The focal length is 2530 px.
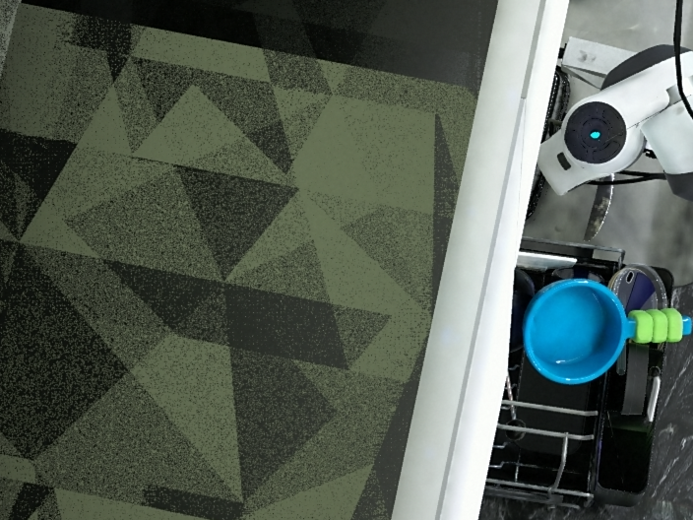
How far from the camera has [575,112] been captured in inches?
109.80

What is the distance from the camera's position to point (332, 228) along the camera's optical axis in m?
1.561

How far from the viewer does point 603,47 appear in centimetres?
295.9

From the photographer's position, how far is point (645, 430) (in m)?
2.907

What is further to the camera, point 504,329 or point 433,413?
point 504,329

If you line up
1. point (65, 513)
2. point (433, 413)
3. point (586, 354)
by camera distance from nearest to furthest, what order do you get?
point (433, 413) → point (65, 513) → point (586, 354)

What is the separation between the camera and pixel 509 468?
9.721 ft

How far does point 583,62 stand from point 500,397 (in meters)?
0.626

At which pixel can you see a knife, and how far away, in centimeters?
(602,204), 318.4 centimeters

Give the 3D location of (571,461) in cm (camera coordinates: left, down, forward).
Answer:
(-26.3, 23.6, 296.1)

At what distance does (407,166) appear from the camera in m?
1.568

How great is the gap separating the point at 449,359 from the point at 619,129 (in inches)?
58.82

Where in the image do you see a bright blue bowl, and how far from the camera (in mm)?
[579, 313], 2822 mm

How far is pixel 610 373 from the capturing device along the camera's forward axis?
2.934 meters

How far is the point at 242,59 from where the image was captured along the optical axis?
1588mm

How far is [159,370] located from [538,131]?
1.759 feet

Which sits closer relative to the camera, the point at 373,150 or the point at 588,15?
the point at 373,150

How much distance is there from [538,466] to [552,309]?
205mm

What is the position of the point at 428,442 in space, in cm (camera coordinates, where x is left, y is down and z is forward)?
(-4.1, 9.1, 126.3)
